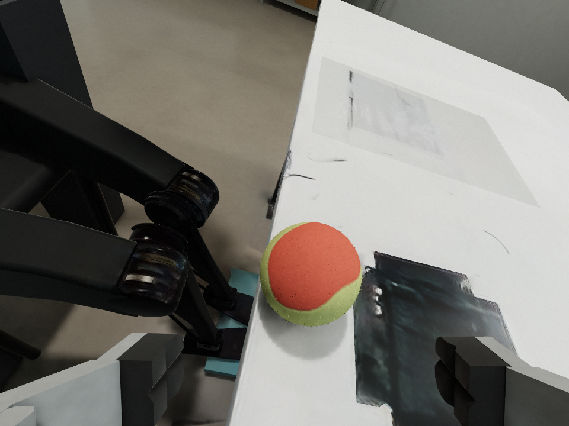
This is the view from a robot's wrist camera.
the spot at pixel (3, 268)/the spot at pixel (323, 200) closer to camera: spot at pixel (323, 200)
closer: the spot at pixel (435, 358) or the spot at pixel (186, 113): spot at pixel (435, 358)
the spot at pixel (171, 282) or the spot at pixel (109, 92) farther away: spot at pixel (109, 92)
